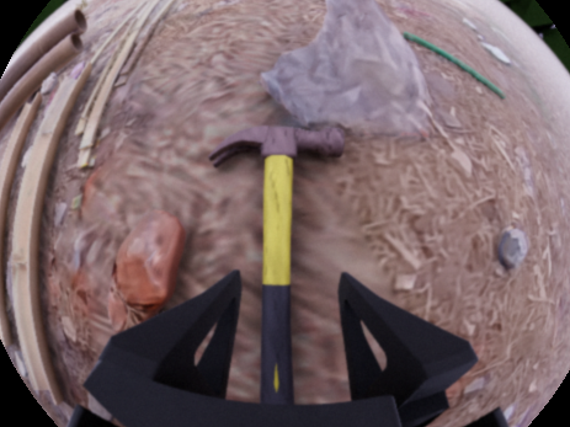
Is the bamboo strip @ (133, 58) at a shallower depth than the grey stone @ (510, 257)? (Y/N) N
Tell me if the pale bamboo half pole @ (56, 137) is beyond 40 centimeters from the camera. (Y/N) N
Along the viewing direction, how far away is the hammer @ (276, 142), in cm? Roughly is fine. 16 centimeters
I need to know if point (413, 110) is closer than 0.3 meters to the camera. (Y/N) Y
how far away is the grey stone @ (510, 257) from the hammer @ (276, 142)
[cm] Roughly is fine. 26 centimeters
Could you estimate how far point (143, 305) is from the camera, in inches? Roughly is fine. 5 inches
